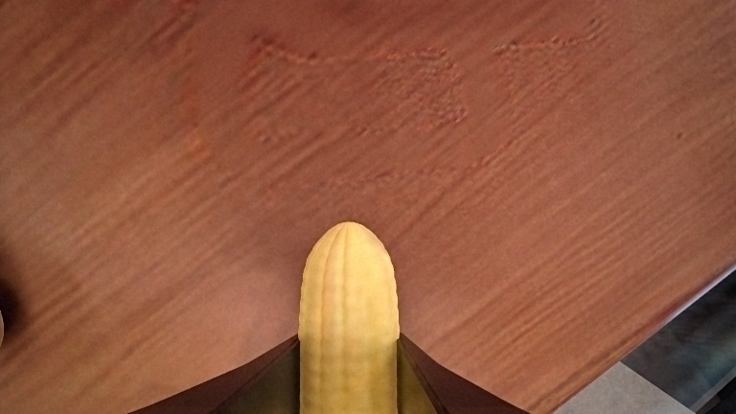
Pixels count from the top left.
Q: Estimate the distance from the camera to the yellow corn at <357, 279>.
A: 9.1 centimetres
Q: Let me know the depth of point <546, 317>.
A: 14.3 centimetres
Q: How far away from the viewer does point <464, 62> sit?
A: 13.3 centimetres
